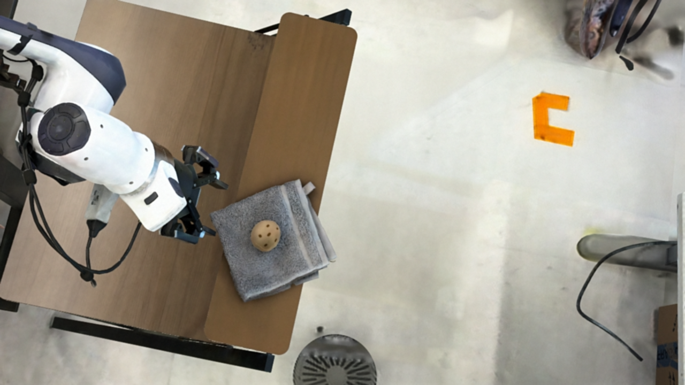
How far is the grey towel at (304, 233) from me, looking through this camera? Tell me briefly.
Approximately 4.7ft.
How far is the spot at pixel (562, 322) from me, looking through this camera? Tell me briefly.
Approximately 7.6ft.
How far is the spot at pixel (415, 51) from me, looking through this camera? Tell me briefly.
Approximately 8.1ft.
